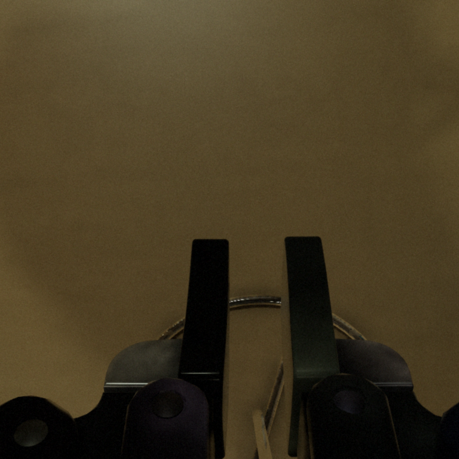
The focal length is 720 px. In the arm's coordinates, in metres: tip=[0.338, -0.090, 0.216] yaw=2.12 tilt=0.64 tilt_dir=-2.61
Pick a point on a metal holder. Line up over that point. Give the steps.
Metal holder: pixel (265, 453)
Going straight down, the gripper lands at: (237, 258)
Error right in the picture ~ 0.011 m
Error up in the picture ~ -0.078 m
Picture right, in the arm's axes = (cos(yaw), sin(yaw)) = (cos(2.12), sin(2.12)) = (-0.522, 0.853)
Picture up, in the arm's axes = (-sin(yaw), cos(yaw)) = (-0.853, -0.522)
Move = error right * picture right + error up * picture up = 0.011 * (-0.522, 0.853) + (-0.078) * (-0.853, -0.522) = (0.061, 0.050) m
Goal = tip + move = (0.338, -0.090) + (0.061, 0.050) = (0.399, -0.040) m
Distance to move = sqrt(0.061**2 + 0.050**2) = 0.079 m
Lined up before the move (within 0.02 m)? 0.079 >= 0.02, so no
